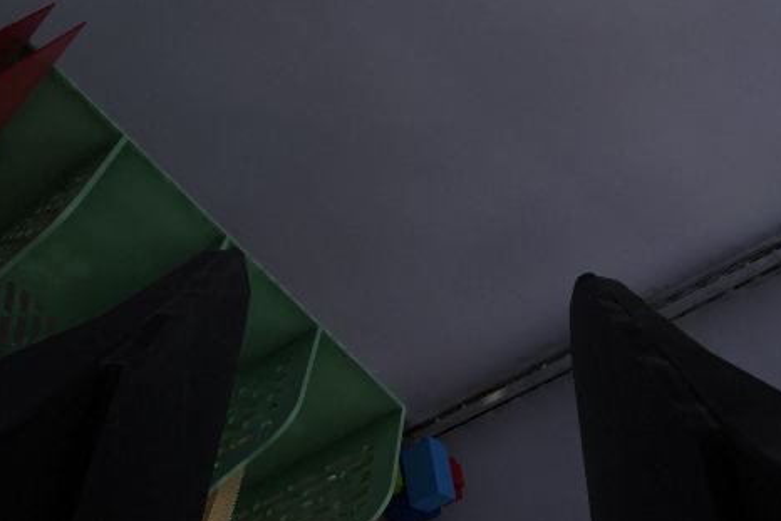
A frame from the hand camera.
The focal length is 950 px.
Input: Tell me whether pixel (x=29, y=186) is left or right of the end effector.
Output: left
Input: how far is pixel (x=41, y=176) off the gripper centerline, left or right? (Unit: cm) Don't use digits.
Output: left: twenty-two centimetres
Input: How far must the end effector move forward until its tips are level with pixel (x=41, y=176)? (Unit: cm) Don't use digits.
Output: twenty-five centimetres
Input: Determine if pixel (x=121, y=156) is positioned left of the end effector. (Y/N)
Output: Y
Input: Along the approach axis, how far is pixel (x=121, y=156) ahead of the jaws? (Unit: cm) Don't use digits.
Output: twenty-five centimetres
